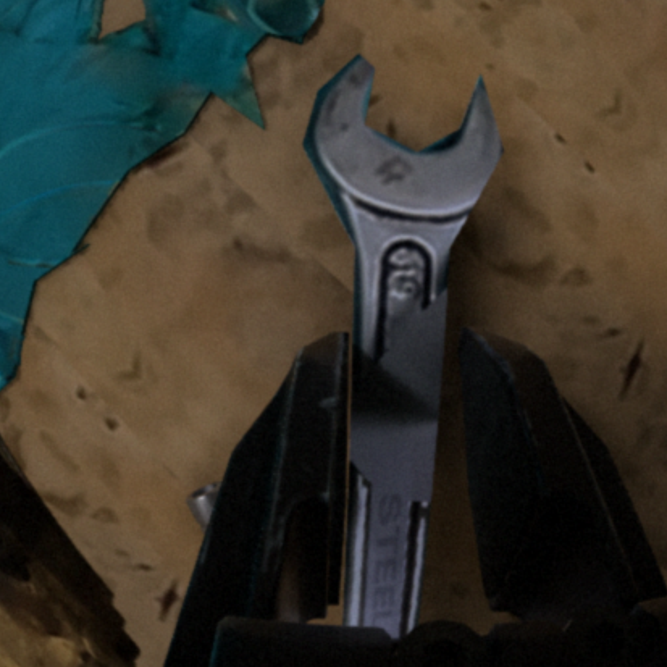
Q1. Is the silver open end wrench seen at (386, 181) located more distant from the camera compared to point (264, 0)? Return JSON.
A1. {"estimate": false}

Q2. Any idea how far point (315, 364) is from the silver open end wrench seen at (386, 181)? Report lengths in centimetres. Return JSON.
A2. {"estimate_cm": 4.3}

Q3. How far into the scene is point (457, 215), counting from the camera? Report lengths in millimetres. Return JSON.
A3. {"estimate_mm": 101}

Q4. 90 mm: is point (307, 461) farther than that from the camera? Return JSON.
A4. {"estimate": false}

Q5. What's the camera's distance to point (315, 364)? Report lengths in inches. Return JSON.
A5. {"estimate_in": 3.0}

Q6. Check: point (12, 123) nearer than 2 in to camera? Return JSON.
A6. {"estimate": false}

